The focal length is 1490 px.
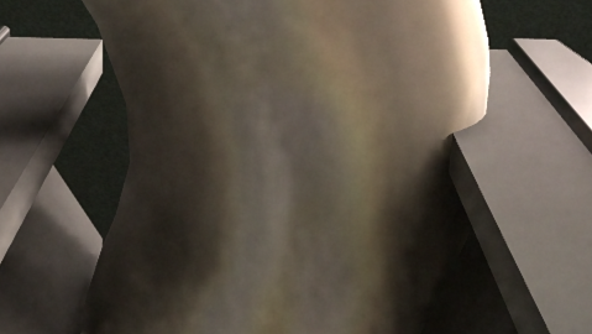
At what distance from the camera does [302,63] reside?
0.277ft

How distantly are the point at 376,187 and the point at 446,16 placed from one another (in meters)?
0.011

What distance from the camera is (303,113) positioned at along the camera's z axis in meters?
0.086

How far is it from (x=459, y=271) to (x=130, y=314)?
0.023m

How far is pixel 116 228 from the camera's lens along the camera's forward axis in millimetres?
103

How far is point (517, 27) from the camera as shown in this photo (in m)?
1.218

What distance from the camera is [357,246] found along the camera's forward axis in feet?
0.299

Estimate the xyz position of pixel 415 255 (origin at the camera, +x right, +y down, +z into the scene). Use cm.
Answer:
(0.7, 0.6, 9.4)

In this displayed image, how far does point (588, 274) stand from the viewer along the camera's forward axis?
0.067 metres

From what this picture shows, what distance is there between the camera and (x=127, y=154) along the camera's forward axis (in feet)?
4.474

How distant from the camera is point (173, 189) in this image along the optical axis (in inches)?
3.65

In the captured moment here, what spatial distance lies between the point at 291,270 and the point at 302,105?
11 millimetres

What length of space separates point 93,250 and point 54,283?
0.013 meters

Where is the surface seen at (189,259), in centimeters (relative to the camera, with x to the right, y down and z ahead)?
(-0.7, 0.6, 9.4)

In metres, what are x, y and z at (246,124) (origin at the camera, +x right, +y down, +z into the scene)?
(-0.003, -0.002, 0.087)

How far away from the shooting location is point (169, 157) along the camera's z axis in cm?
9.2

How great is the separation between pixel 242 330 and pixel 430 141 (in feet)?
0.056
